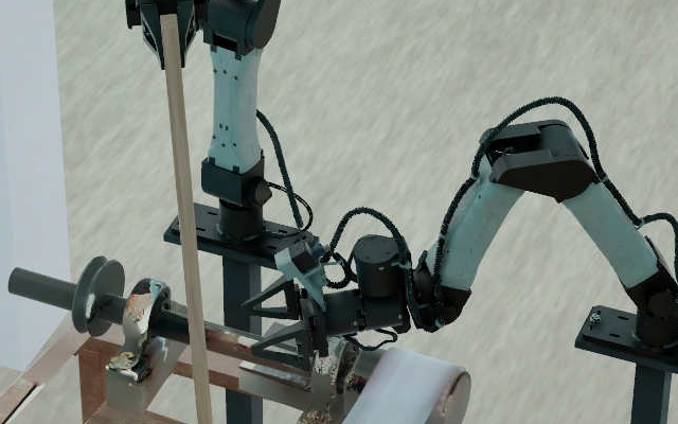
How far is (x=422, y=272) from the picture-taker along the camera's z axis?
3725 millimetres

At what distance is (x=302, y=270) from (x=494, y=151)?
0.959 feet

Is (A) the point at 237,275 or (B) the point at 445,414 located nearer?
(B) the point at 445,414

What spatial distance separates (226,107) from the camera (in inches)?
152.53

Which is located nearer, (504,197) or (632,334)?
(504,197)

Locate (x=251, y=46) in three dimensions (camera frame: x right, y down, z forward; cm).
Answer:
(-11.8, -22.3, 379.9)

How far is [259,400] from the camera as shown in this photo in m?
4.24

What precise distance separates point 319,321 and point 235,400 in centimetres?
59.4

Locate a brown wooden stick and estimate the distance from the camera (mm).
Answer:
(204, 400), 3777 mm

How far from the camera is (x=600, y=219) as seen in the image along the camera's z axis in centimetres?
368.3

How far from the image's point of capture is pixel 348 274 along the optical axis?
12.124 feet

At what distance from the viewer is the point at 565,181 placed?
360.5cm

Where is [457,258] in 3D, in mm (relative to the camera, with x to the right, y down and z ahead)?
(153, 60, 3669)

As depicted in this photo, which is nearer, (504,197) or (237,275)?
(504,197)

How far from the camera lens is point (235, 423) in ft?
13.94

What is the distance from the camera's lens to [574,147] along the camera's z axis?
3614mm

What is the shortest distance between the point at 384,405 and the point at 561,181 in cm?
40.7

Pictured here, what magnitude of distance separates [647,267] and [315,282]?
0.45 meters
